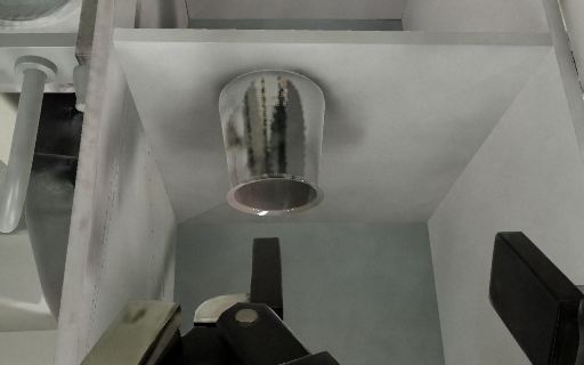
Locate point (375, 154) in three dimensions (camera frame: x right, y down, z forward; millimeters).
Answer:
(62, -21, 447)

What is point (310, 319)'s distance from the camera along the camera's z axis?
541mm

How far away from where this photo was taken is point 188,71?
343 mm

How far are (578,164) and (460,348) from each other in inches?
9.19

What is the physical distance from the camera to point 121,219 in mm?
335

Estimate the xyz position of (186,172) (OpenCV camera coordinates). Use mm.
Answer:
(-82, -7, 468)

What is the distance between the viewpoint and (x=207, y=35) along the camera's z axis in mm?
321

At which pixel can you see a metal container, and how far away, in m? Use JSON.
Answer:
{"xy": [262, 175], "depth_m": 0.320}

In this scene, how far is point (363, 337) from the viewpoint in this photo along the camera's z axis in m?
0.537

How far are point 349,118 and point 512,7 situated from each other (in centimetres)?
12.3

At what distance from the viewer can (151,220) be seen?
0.431 metres

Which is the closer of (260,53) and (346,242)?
(260,53)

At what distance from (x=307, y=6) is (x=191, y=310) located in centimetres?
34.4

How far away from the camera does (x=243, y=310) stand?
12.0 centimetres

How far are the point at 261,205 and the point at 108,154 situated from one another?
0.096 m

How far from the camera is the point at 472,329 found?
46.0cm

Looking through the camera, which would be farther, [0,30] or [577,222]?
[0,30]

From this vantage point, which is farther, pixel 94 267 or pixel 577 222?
pixel 577 222
